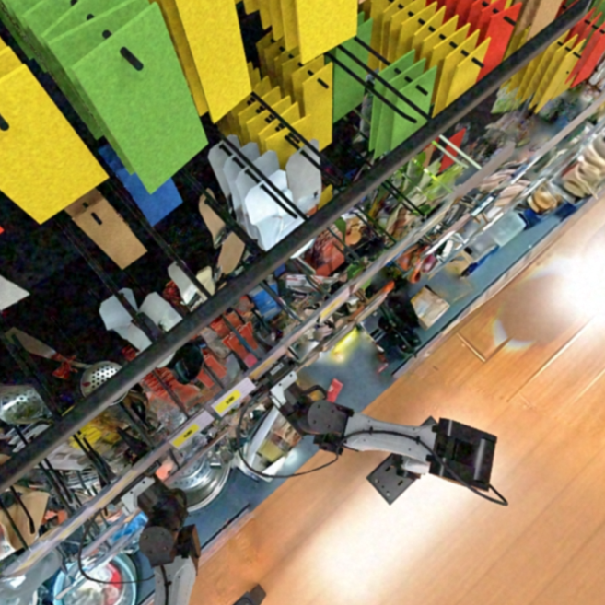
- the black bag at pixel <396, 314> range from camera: 1.76 m
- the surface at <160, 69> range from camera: 0.39 m
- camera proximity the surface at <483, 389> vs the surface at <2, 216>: the surface at <2, 216>
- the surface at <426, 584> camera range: 1.78 m
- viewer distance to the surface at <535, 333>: 2.00 m
